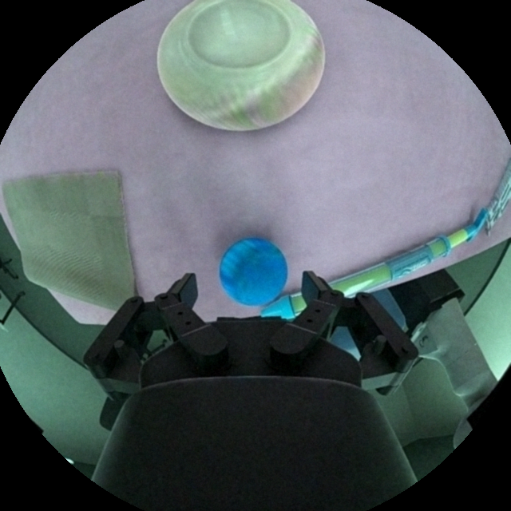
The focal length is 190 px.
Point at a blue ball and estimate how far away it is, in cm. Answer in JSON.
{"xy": [252, 259], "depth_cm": 15.1}
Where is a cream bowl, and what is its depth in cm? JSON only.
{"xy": [220, 41], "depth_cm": 5.1}
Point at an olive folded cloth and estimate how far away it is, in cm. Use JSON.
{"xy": [74, 245], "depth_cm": 17.9}
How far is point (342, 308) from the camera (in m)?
0.099
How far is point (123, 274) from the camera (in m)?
0.210
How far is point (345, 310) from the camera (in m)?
0.099
